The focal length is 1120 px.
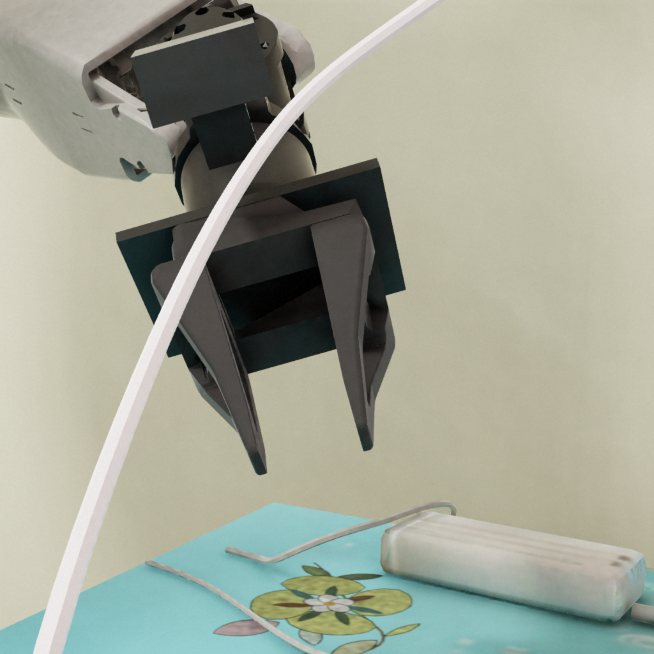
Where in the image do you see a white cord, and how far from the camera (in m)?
(84,525), 0.157 m

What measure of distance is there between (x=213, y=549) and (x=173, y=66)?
429 millimetres

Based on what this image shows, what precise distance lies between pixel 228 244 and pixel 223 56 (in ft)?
0.228

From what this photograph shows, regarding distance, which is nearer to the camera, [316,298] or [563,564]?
[316,298]

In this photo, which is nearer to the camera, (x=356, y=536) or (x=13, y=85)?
(x=13, y=85)

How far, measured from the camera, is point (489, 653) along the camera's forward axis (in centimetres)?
57.6

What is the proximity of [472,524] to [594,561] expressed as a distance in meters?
0.090

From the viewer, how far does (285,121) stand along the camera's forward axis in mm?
240

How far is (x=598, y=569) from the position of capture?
62.9 cm

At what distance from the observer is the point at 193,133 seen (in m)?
0.463

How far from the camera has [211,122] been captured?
405 mm

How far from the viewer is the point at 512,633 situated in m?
0.604

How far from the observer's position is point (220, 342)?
0.381 m

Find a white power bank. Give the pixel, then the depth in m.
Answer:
(612, 588), 0.617 m

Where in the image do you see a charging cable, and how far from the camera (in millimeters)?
(225, 597), 632 millimeters

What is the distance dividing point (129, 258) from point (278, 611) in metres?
0.276

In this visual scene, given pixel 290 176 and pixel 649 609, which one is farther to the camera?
pixel 649 609

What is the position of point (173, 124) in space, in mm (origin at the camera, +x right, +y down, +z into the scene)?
(-69, -91, 500)

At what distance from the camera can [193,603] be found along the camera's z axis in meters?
0.629

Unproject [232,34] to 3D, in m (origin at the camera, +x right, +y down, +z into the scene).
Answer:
(-0.031, -0.095, 0.364)
